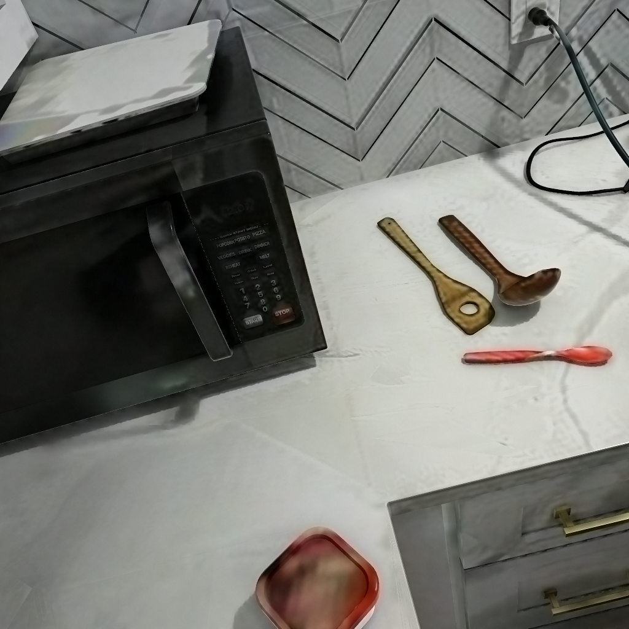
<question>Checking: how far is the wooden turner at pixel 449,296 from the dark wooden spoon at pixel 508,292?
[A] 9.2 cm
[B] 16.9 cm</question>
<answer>[A] 9.2 cm</answer>
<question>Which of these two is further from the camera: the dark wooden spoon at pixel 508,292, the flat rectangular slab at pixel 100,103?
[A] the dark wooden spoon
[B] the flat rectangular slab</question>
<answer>[A] the dark wooden spoon</answer>
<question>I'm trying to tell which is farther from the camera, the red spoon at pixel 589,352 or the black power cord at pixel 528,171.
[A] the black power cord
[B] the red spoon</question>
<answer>[A] the black power cord</answer>
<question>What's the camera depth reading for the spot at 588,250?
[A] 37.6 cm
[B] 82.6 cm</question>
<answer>[B] 82.6 cm</answer>
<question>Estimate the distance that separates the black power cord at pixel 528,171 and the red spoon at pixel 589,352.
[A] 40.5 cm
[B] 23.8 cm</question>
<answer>[A] 40.5 cm</answer>
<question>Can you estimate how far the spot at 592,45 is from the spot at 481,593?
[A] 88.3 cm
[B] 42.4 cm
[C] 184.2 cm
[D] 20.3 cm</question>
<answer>[A] 88.3 cm</answer>
